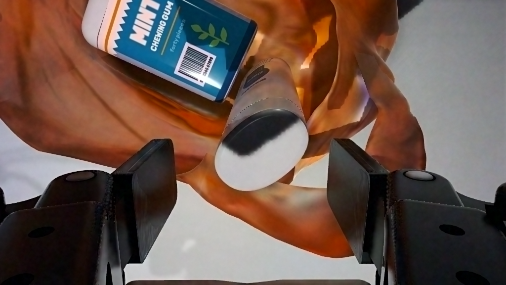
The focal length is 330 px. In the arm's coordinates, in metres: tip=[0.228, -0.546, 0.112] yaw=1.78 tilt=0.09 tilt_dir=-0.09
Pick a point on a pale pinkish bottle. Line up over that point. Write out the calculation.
Pale pinkish bottle: at (252, 87)
Where the gripper would land: (253, 148)
Gap right in the picture ≈ -0.001 m
Gap up in the picture ≈ 0.016 m
Picture right, in the arm's axes = (cos(yaw), sin(yaw)) = (cos(1.78), sin(1.78)) = (-0.208, 0.978)
Picture up, in the arm's axes = (-sin(yaw), cos(yaw)) = (-0.978, -0.208)
Move = gap right * picture right + gap up * picture up = -0.001 * (-0.208, 0.978) + 0.016 * (-0.978, -0.208) = (-0.015, -0.004) m
Goal = tip + move = (0.228, -0.546) + (-0.015, -0.004) = (0.213, -0.550) m
Length of the move = sqrt((-0.015)^2 + (-0.004)^2) = 0.016 m
Lined up to begin with (within 0.02 m)? 0.016 < 0.02, so yes
